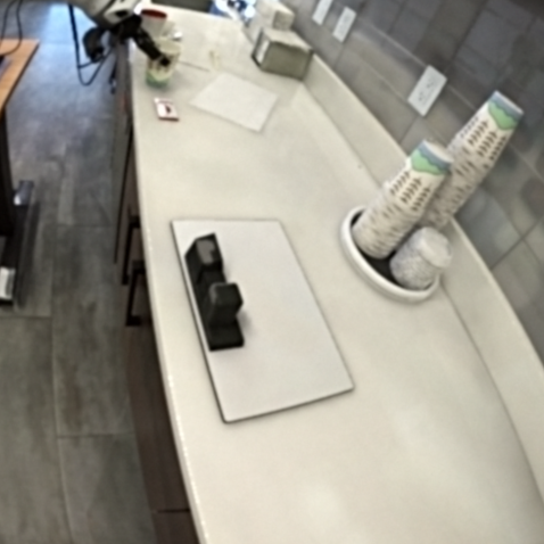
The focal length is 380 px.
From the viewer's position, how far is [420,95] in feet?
2.550

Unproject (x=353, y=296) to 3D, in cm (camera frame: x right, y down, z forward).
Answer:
(13.9, 4.3, 63.1)

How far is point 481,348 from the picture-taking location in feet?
2.179

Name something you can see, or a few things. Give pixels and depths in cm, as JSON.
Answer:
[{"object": "white napkin", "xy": [225, 95], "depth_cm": 91.5}, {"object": "round white cup tray", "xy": [386, 283], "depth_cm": 64.8}, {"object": "patterned paper coffee cup", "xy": [154, 79], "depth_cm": 79.2}, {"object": "white rectangular slab", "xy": [295, 336], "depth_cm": 52.9}]

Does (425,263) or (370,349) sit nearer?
(370,349)

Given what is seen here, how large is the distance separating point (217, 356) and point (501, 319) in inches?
20.94

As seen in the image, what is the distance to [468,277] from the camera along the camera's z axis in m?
0.695

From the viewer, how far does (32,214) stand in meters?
1.488

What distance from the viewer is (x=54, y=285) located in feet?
4.419

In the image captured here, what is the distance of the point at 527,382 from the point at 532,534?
29.1 cm

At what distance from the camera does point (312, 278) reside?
0.621 m

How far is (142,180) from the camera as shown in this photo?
2.004 ft

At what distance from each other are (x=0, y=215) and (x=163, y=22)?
94.2 centimetres

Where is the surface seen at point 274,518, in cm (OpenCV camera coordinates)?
(0.8, 28.4, 36.8)

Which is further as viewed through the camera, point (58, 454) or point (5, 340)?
point (5, 340)

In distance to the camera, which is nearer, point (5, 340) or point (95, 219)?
point (5, 340)

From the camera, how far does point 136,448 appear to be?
1123mm

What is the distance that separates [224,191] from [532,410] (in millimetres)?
713
